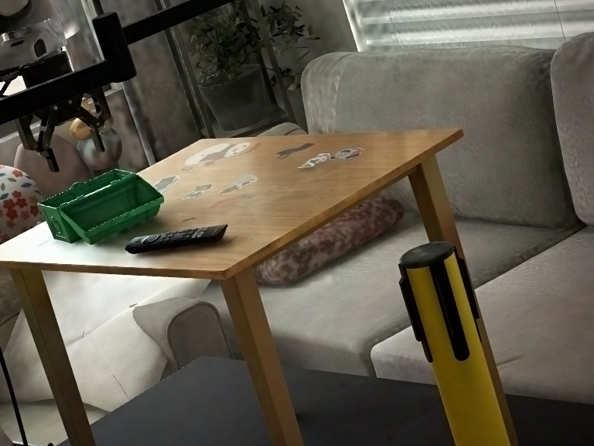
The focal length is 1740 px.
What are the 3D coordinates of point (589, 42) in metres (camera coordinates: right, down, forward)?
(0.581, -0.359, 3.457)

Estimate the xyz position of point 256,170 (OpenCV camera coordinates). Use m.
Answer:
(-0.063, -0.081, 2.695)

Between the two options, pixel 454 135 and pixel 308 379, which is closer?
pixel 454 135

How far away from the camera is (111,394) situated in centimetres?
359.8

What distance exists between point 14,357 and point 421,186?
61.33 inches

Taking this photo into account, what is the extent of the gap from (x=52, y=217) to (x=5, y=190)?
1.46 m

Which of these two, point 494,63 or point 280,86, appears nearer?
point 494,63

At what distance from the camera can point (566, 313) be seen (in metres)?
3.17

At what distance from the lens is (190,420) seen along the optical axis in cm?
320.8

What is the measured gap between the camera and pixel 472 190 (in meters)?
3.80

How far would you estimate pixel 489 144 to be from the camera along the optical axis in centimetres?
371.0

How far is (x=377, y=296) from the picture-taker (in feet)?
11.71

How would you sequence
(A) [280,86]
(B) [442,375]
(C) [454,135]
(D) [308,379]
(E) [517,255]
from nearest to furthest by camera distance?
1. (B) [442,375]
2. (C) [454,135]
3. (D) [308,379]
4. (E) [517,255]
5. (A) [280,86]

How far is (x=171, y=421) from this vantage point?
3233 millimetres

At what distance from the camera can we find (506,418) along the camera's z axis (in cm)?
268.4

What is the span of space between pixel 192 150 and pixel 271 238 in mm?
650

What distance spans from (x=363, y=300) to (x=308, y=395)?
46.2 cm
